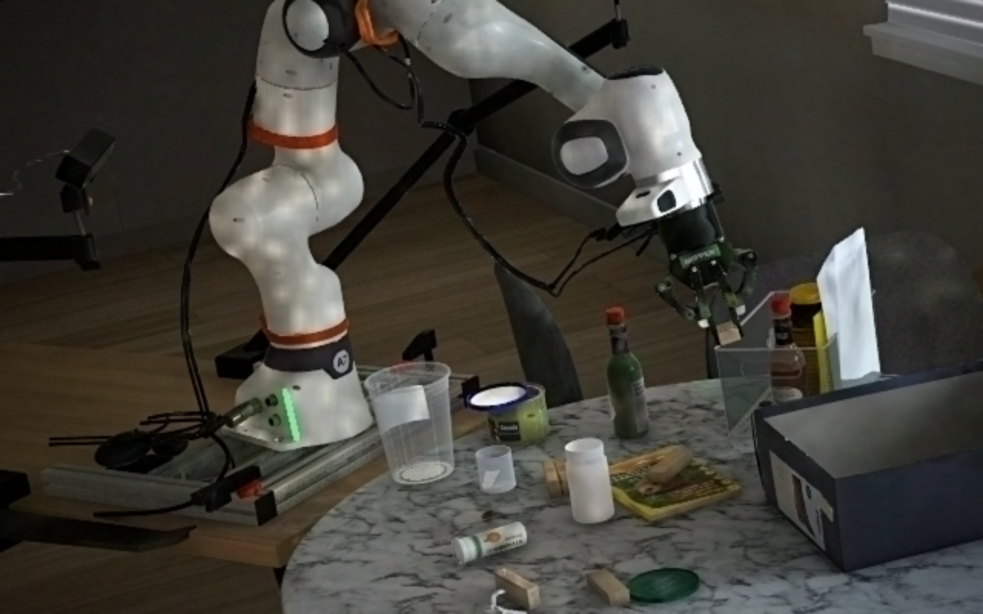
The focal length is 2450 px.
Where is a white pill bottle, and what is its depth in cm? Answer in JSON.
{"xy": [587, 484], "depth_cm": 300.9}
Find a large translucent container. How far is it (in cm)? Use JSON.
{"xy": [426, 415], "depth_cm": 321.7}
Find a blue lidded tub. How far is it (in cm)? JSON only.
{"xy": [519, 422], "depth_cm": 333.1}
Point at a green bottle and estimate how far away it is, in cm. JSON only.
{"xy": [624, 401], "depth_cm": 327.3}
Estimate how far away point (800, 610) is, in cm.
269.8
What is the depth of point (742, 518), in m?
2.97
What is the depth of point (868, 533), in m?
2.77
